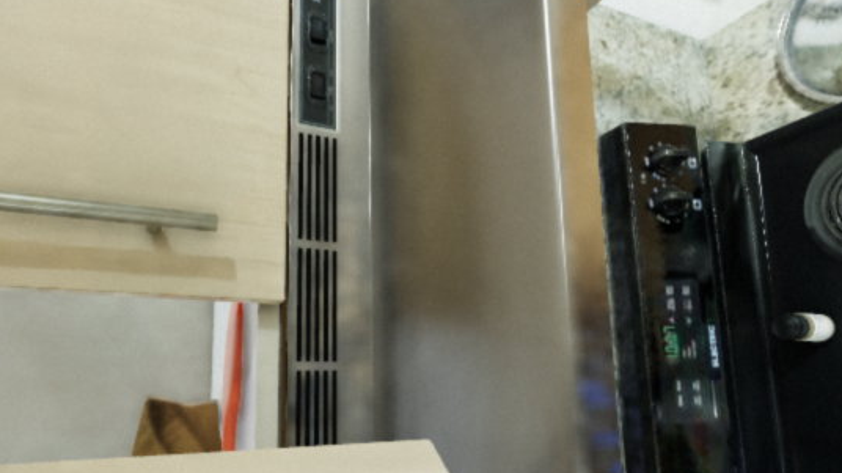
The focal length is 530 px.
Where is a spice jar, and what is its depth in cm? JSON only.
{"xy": [823, 326], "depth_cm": 81.2}
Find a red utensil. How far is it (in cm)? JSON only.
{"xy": [231, 344], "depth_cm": 43.2}
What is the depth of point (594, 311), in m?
0.296
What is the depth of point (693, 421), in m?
0.811
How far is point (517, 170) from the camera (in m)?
0.319
